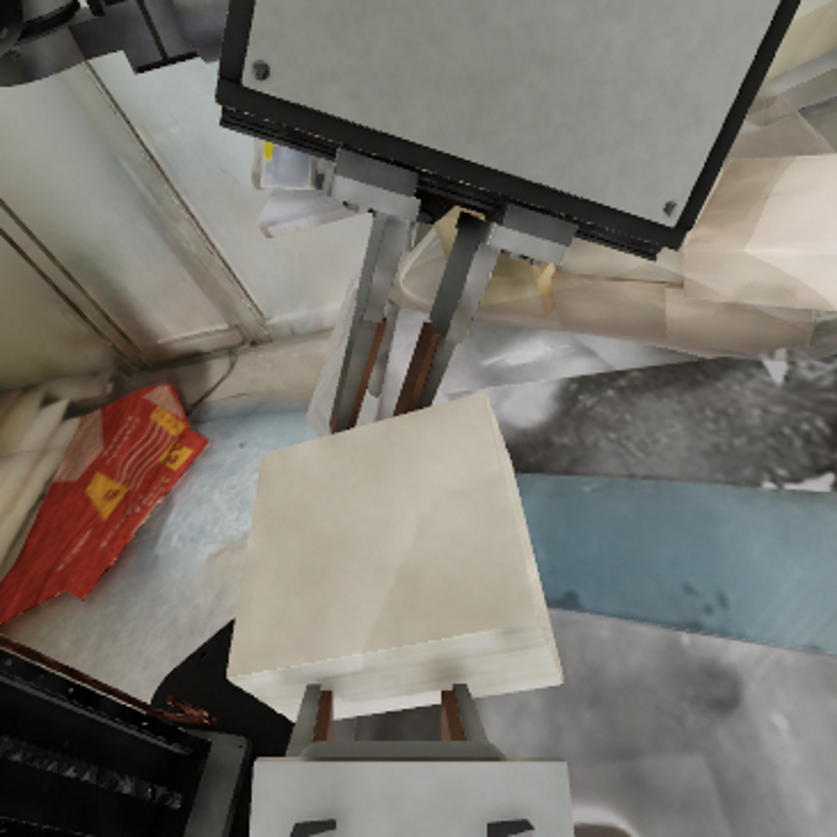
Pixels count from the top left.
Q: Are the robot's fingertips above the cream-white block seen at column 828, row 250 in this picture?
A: no
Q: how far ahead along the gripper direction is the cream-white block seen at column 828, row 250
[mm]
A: 130
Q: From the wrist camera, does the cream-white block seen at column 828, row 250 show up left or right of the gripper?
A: right
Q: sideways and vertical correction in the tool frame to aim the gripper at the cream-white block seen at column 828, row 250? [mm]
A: 208 to the right; 142 up
